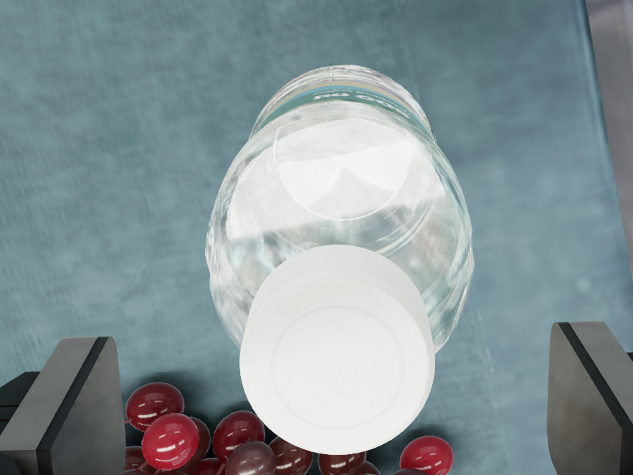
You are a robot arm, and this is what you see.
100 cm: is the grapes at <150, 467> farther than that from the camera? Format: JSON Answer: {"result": false}
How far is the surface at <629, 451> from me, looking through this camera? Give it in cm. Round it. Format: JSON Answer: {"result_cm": 12}
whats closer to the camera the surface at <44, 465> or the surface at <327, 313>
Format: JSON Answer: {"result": "surface at <44, 465>"}
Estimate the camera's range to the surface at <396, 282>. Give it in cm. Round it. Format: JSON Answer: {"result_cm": 18}
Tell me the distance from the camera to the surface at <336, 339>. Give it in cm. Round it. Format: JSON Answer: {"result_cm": 17}
